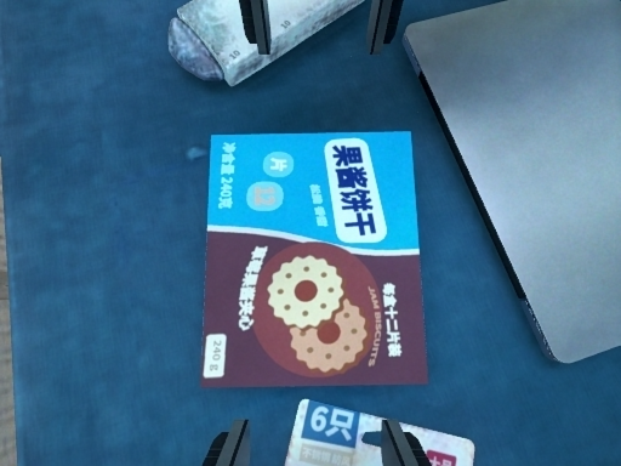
How far does the hand have to reach forward to get level with the surface at (352,432)? [cm] Leave out the unit. -> 7
I need to line up with the surface at (501,30). How far sideways? [cm] -> 17 right
Quick check: fingertips to the surface at (307,234), along the approach axis, how far? [cm] Leave out the unit. -> 6
What's the depth of the surface at (501,30) in this frame? [cm] Leave out the unit. -> 28
left or right for the surface at (352,432) -> right
